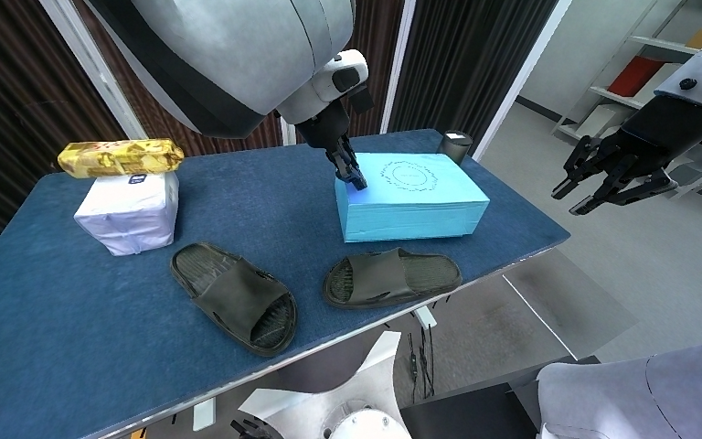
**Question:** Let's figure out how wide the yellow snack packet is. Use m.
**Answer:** 0.06

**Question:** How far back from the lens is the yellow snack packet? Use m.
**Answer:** 0.42

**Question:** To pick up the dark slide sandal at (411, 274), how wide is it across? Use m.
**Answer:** 0.10

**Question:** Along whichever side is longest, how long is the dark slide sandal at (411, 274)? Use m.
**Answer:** 0.27

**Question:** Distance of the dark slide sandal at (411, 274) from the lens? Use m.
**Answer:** 0.45

